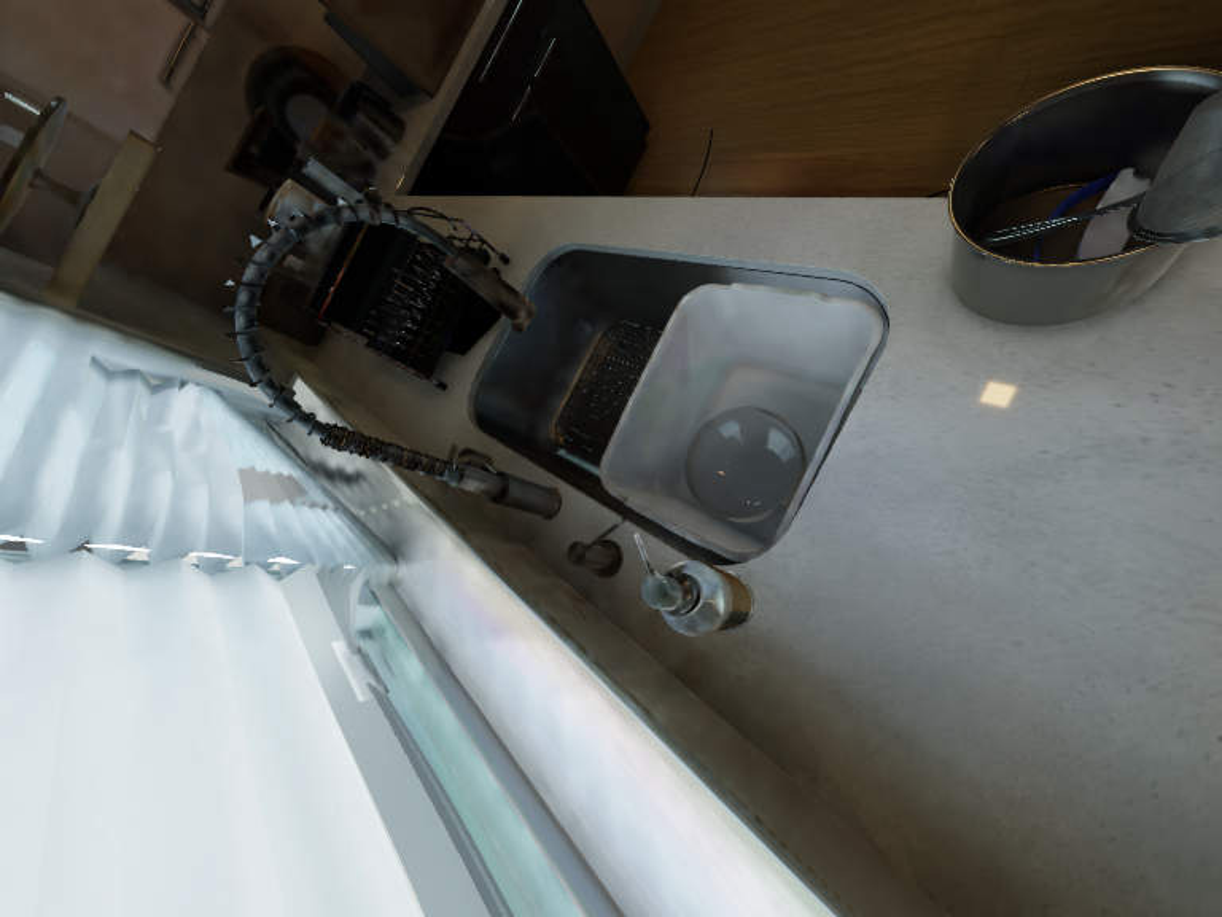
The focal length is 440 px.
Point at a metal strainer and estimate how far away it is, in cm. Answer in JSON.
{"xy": [1183, 220], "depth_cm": 28.3}
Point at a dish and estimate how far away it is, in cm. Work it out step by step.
Pixel: (726, 451)
Opposite edges: (718, 517), (771, 410)
Size in pixels = √((771 − 718)² + (517 − 410)²) = 119 px
Physical size ≈ 19.2 cm
Depth = focal length × physical size / size in pixels = 440 × 19.2 / 119 = 71.0 cm
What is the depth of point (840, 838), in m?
0.363
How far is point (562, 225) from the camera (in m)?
0.882
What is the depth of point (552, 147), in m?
1.260
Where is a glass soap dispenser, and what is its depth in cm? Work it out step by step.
Pixel: (696, 612)
Opposite edges: (672, 627), (700, 560)
Size in pixels = √((700 − 672)² + (627 − 560)²) = 73 px
Physical size ≈ 6.4 cm
Depth = focal length × physical size / size in pixels = 440 × 6.4 / 73 = 38.6 cm
